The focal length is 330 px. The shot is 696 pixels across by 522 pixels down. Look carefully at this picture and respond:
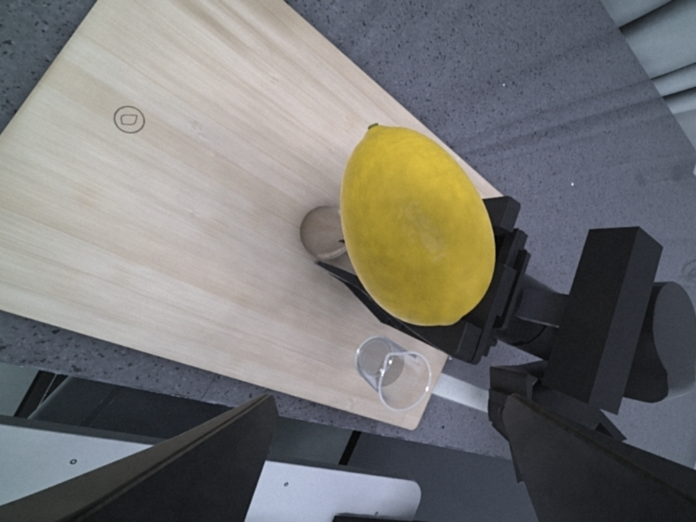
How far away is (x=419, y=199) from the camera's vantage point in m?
0.117

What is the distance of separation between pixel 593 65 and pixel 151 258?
577mm

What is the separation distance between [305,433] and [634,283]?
1.289 metres

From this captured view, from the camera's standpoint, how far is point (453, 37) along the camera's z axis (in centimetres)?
33.4

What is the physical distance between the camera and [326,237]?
0.802ft

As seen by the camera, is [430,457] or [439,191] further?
[430,457]

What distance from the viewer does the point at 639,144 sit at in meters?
0.475

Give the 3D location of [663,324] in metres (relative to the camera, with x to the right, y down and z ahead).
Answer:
(0.179, 0.036, 0.164)

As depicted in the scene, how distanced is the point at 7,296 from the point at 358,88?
0.277 meters

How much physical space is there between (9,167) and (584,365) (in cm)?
33.2

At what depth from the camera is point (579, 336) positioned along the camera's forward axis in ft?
0.496

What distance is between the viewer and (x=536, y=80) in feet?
1.254

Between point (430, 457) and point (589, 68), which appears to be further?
point (430, 457)

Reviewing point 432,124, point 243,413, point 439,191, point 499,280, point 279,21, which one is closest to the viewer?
point 243,413

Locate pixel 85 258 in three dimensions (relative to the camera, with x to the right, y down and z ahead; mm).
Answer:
(-163, -2, 230)

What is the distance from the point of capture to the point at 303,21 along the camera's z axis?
26.3cm

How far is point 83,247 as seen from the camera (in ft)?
0.753
